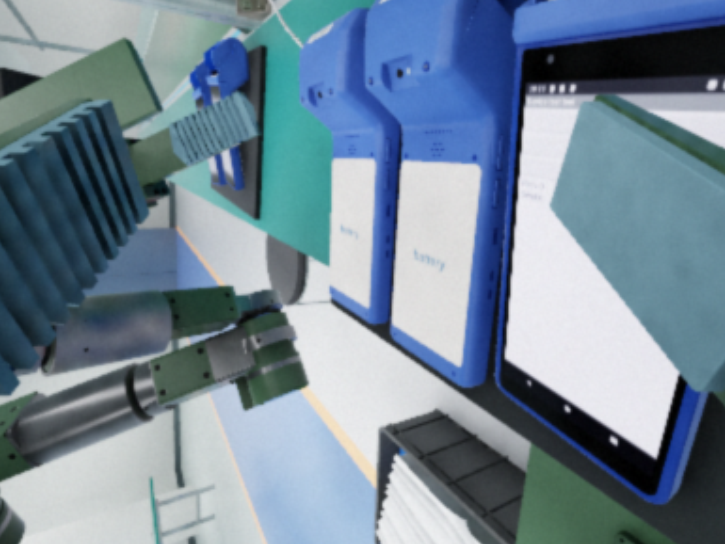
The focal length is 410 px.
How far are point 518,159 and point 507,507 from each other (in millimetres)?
1093

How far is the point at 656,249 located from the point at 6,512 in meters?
0.687

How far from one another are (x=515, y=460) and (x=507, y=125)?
3.926 feet

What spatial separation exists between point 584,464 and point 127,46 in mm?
249

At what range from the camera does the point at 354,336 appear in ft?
6.314

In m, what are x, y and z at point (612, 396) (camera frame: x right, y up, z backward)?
(0.094, -0.045, -0.161)

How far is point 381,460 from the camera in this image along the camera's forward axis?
1.363 metres

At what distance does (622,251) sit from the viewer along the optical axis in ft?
0.212

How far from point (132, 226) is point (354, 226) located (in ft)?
0.823

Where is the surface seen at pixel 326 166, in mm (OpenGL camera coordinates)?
(-39, 114, -419)

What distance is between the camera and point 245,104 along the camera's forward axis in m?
0.215

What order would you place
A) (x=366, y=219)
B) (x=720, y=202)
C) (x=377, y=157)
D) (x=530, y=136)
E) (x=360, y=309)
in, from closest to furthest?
(x=720, y=202) → (x=530, y=136) → (x=377, y=157) → (x=366, y=219) → (x=360, y=309)

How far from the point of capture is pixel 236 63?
0.576 meters

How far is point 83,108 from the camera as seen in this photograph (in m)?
0.067

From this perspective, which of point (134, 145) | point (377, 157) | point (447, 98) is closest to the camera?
point (447, 98)

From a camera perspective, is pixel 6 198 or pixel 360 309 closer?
pixel 6 198

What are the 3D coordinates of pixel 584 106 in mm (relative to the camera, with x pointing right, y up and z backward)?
(40, 30, -72)

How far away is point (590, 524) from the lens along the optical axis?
0.737 m

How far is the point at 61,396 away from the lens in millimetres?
436

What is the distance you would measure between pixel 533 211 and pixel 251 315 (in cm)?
35.1

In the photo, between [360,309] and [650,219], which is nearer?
[650,219]

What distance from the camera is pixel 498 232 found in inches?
8.60

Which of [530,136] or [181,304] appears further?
[181,304]
